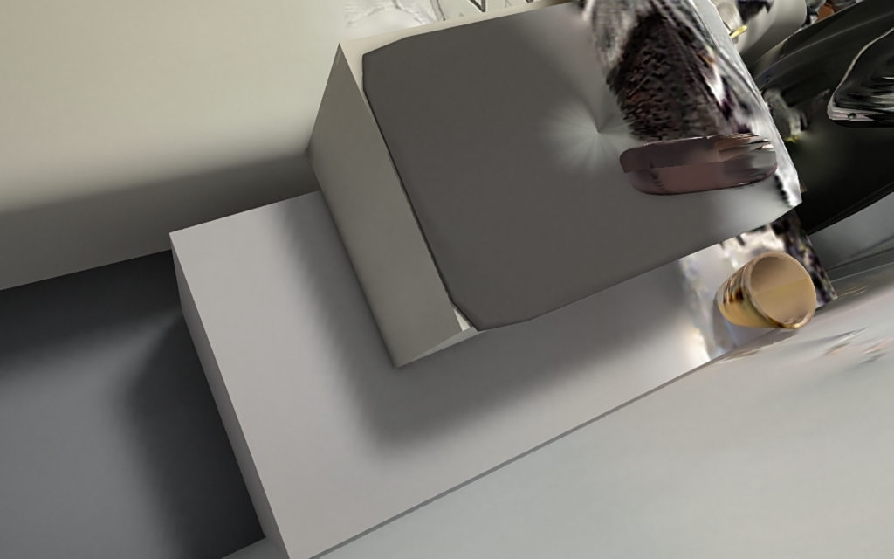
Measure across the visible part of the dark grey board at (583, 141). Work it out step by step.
Actual size ≈ 29.9 cm
Opposite edges: (530, 10), (638, 274)
Apparent size = sqrt((638 - 530)^2 + (274 - 10)^2) = 285 px
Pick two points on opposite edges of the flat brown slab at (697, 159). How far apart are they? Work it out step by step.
Actual size ≈ 6.0 cm
Opposite edges: (695, 137), (701, 192)
Apparent size = sqrt((701 - 695)^2 + (192 - 137)^2) = 55 px
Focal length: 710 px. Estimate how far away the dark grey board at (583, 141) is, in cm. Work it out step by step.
Distance from the camera = focal length * actual size / apparent size = 710 * 29.9 / 285 = 74.5 cm
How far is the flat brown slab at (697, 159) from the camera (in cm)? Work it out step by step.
Distance from the camera = focal length * actual size / apparent size = 710 * 6.0 / 55 = 77.5 cm
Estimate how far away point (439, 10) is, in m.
0.967
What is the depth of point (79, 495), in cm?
110.7
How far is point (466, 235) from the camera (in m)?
0.652
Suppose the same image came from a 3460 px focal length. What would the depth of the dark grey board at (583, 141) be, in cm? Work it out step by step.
Distance from the camera = focal length * actual size / apparent size = 3460 * 29.9 / 285 = 363.0 cm
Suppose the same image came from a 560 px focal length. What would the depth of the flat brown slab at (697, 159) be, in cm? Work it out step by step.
Distance from the camera = focal length * actual size / apparent size = 560 * 6.0 / 55 = 61.1 cm
